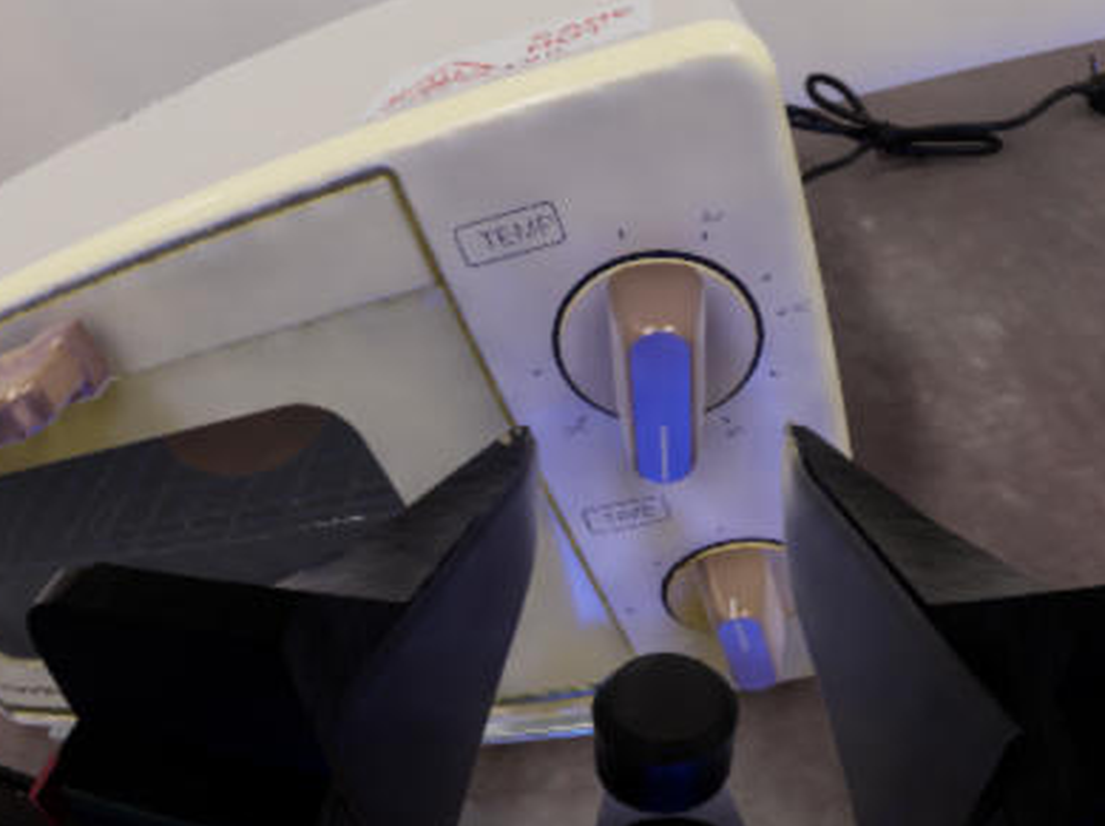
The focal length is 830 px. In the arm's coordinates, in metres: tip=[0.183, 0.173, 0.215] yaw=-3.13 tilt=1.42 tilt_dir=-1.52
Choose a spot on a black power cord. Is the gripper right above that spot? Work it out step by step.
Black power cord: pixel (879, 134)
Where the gripper would land: (783, 796)
Offset right in the picture ≈ 0.117 m
Offset up in the picture ≈ 0.376 m
Picture right, in the arm's axes = (cos(yaw), sin(yaw)) = (cos(-3.13), sin(-3.13)) = (-1.000, -0.012)
Picture up, in the arm's axes = (-sin(yaw), cos(yaw)) = (0.012, -1.000)
Move = offset right × picture right + offset up × picture up = 0.117 × (-1.000, -0.012) + 0.376 × (0.012, -1.000) = (-0.112, -0.377) m
New position = tip + move = (0.183, 0.173) + (-0.112, -0.377) = (0.071, -0.204) m
Length of the move = √((-0.112)² + (-0.377)²) = 0.393 m
Lined up (within 0.02 m)? 0.393 ≥ 0.02, so no
